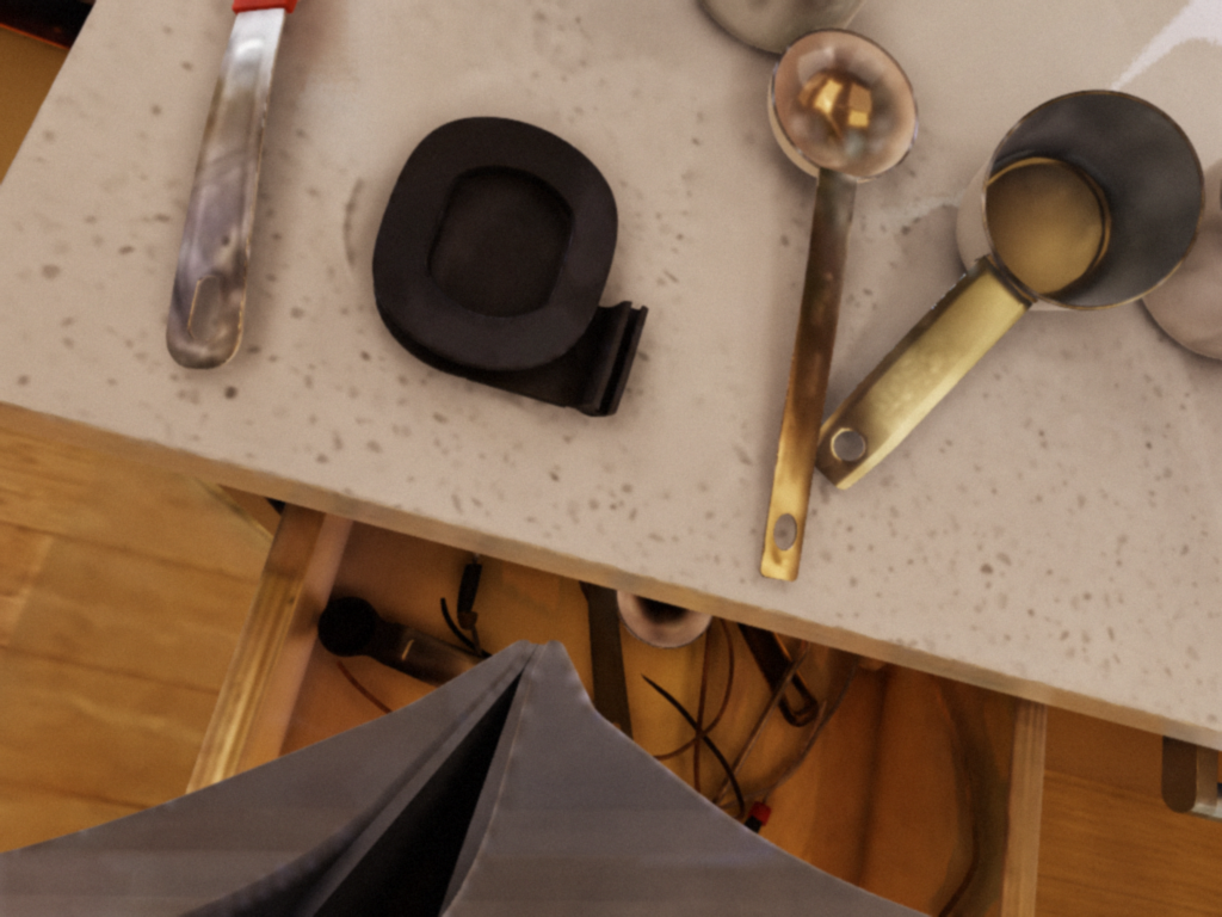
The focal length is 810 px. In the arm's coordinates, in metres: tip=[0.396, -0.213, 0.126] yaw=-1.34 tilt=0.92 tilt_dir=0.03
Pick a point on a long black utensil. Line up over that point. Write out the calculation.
Long black utensil: pixel (352, 632)
Where the gripper would land: (444, 657)
Error right in the picture ~ -0.035 m
Error up in the picture ~ 0.009 m
Picture right, in the arm's axes = (cos(yaw), sin(yaw)) = (cos(-1.34), sin(-1.34)) = (0.229, -0.973)
Picture up, in the arm's axes = (-sin(yaw), cos(yaw)) = (0.973, 0.229)
Move = error right * picture right + error up * picture up = -0.035 * (0.229, -0.973) + 0.009 * (0.973, 0.229) = (0.001, 0.036) m
Goal = tip + move = (0.396, -0.213) + (0.001, 0.036) = (0.397, -0.177) m
Distance to move = sqrt(0.001**2 + 0.036**2) = 0.036 m
Lined up to begin with (within 0.02 m)? 0.036 >= 0.02, so no
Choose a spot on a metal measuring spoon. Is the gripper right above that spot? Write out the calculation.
Metal measuring spoon: pixel (837, 114)
Where the gripper would land: (444, 657)
Error right in the picture ~ 0.097 m
Error up in the picture ~ 0.153 m
Picture right, in the arm's axes = (cos(yaw), sin(yaw)) = (cos(-1.34), sin(-1.34)) = (0.229, -0.973)
Picture up, in the arm's axes = (-sin(yaw), cos(yaw)) = (0.973, 0.229)
Move = error right * picture right + error up * picture up = 0.097 * (0.229, -0.973) + 0.153 * (0.973, 0.229) = (0.171, -0.059) m
Goal = tip + move = (0.396, -0.213) + (0.171, -0.059) = (0.567, -0.272) m
Distance to move = sqrt(0.171**2 + (-0.059)**2) = 0.181 m
Lined up (within 0.02 m)? 0.181 >= 0.02, so no
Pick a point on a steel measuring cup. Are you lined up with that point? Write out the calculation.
Steel measuring cup: pixel (1092, 210)
Where the gripper would land: (444, 657)
Error right in the picture ~ 0.170 m
Error up in the picture ~ 0.126 m
Picture right, in the arm's axes = (cos(yaw), sin(yaw)) = (cos(-1.34), sin(-1.34)) = (0.229, -0.973)
Picture up, in the arm's axes = (-sin(yaw), cos(yaw)) = (0.973, 0.229)
Move = error right * picture right + error up * picture up = 0.170 * (0.229, -0.973) + 0.126 * (0.973, 0.229) = (0.162, -0.137) m
Goal = tip + move = (0.396, -0.213) + (0.162, -0.137) = (0.558, -0.350) m
Distance to move = sqrt(0.162**2 + (-0.137)**2) = 0.212 m
Lined up (within 0.02 m)? 0.212 >= 0.02, so no
